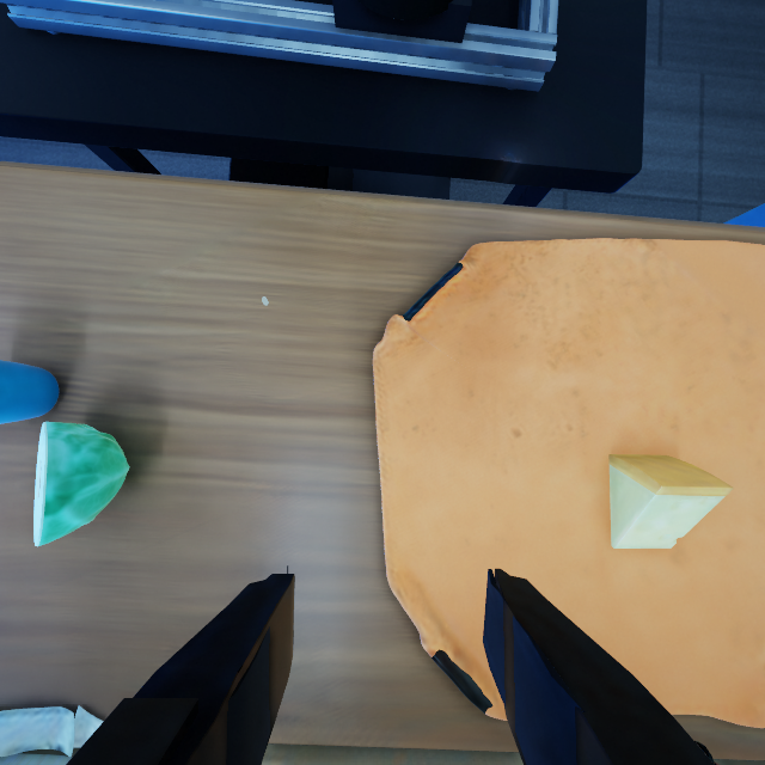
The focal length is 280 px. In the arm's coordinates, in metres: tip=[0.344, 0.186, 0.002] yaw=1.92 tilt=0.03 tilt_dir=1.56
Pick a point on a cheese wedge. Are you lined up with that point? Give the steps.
Cheese wedge: at (661, 484)
Going straight down, the gripper lands at: (382, 496)
Gap right in the picture ≈ 0.143 m
Gap up in the picture ≈ 0.015 m
Picture right, in the arm's axes = (cos(yaw), sin(yaw)) = (cos(1.92), sin(1.92)) = (-0.342, 0.940)
Picture up, in the arm's axes = (-sin(yaw), cos(yaw)) = (-0.940, -0.342)
Move = gap right × picture right + gap up × picture up = 0.143 × (-0.342, 0.940) + 0.015 × (-0.940, -0.342) = (-0.063, 0.129) m
Goal = tip + move = (0.344, 0.186) + (-0.063, 0.129) = (0.281, 0.315) m
Length of the move = √((-0.063)² + 0.129²) = 0.144 m
Lined up (within 0.02 m)? 0.144 ≥ 0.02, so no
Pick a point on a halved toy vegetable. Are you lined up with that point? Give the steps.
Halved toy vegetable: at (67, 485)
Going straight down, the gripper lands at: (382, 496)
Gap right in the picture ≈ -0.141 m
Gap up in the picture ≈ 0.022 m
Picture right, in the arm's axes = (cos(yaw), sin(yaw)) = (cos(1.92), sin(1.92)) = (-0.342, 0.940)
Picture up, in the arm's axes = (-sin(yaw), cos(yaw)) = (-0.940, -0.342)
Move = gap right × picture right + gap up × picture up = -0.141 × (-0.342, 0.940) + 0.022 × (-0.940, -0.342) = (0.028, -0.140) m
Goal = tip + move = (0.344, 0.186) + (0.028, -0.140) = (0.372, 0.046) m
Length of the move = √(0.028² + (-0.140)²) = 0.143 m
Lined up (within 0.02 m)? 0.143 ≥ 0.02, so no
